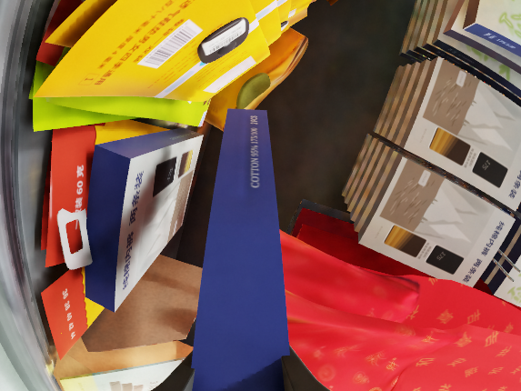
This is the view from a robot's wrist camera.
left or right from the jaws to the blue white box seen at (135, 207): Left
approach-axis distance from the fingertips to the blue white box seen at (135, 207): 113 mm
